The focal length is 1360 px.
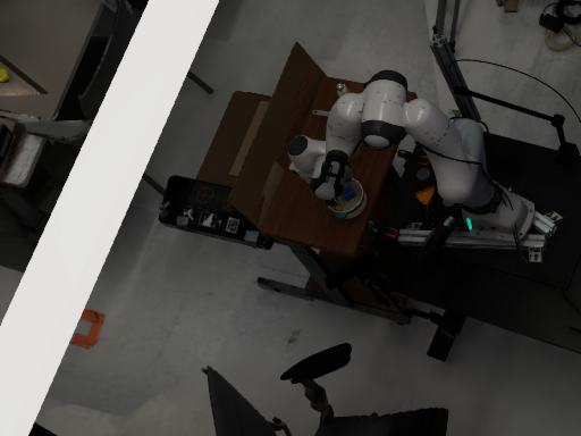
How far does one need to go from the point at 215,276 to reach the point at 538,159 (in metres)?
1.56

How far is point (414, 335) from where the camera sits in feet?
16.12

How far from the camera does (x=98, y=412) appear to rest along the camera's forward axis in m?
5.23

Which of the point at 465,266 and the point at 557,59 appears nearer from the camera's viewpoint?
the point at 465,266

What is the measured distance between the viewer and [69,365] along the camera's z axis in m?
5.37

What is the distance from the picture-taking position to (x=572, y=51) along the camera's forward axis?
519.4 centimetres

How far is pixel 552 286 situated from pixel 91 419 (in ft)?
6.62

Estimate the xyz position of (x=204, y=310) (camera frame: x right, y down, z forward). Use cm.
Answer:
(-33.2, 35.8, 526.1)

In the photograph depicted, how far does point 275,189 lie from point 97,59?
1255 millimetres

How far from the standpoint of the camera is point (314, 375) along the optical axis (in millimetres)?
4166

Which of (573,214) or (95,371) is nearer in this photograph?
(573,214)

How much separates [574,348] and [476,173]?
602 millimetres

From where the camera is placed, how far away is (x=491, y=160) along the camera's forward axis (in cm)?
430.9

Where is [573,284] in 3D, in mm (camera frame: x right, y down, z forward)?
(843, 198, 4044)

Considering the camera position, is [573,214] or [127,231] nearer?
[573,214]

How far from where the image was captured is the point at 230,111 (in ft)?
15.87

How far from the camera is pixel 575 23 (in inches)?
205.88

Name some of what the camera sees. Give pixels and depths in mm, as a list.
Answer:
- chair (362,427): 4291 mm
